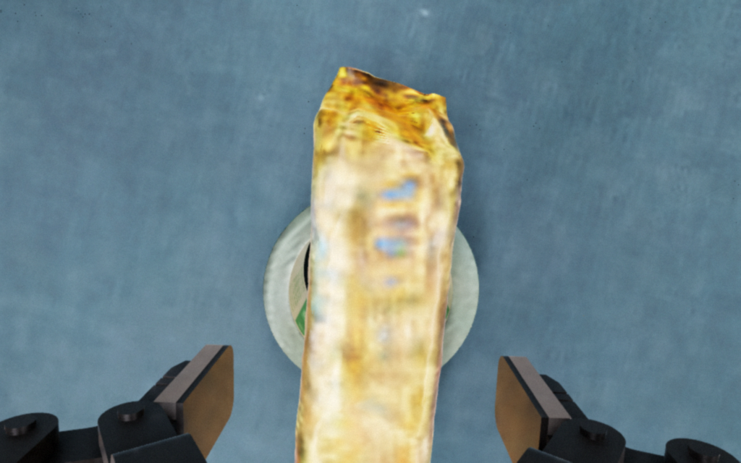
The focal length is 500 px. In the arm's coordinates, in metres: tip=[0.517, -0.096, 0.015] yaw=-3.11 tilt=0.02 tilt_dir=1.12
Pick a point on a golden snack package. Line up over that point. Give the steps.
Golden snack package: pixel (365, 291)
Spot straight below the gripper: (368, 335)
Error right in the image: about -0.001 m
Error up in the image: about 0.016 m
Image right, in the arm's axes = (cos(yaw), sin(yaw)) = (cos(-3.11), sin(-3.11)) = (-1.000, -0.032)
Image up, in the arm's axes = (-sin(yaw), cos(yaw)) = (0.032, -1.000)
Move = error right * image right + error up * image up = -0.001 * (-1.000, -0.032) + 0.016 * (0.032, -1.000) = (0.002, -0.016) m
Goal = tip + move = (0.517, -0.096) + (0.002, -0.016) = (0.519, -0.112) m
Distance to move = sqrt(0.002^2 + (-0.016)^2) = 0.016 m
Lined up before moving (within 0.02 m)? 0.016 < 0.02, so yes
